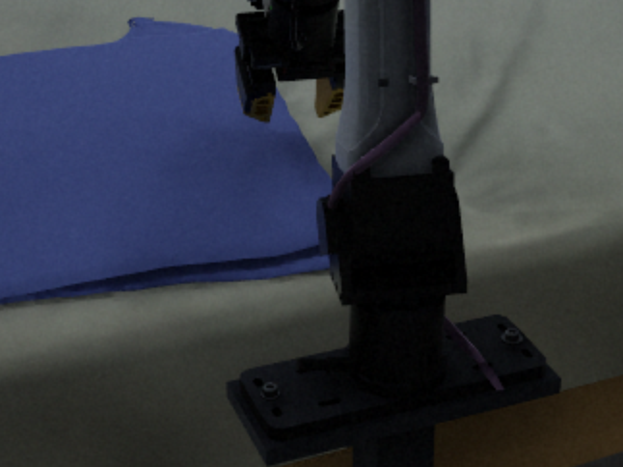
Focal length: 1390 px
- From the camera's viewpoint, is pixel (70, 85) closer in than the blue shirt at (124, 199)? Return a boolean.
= False
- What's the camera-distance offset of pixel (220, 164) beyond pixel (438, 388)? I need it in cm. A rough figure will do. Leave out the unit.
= 29
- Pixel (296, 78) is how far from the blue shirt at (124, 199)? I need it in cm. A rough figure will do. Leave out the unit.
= 17
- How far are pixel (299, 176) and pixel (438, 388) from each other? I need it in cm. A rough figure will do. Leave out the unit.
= 33
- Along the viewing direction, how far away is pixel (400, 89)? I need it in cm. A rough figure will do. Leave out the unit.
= 85
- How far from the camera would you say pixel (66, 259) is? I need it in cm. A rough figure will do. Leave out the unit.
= 107
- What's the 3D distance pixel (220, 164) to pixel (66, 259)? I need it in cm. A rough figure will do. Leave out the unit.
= 19
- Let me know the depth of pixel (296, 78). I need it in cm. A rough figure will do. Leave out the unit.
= 117
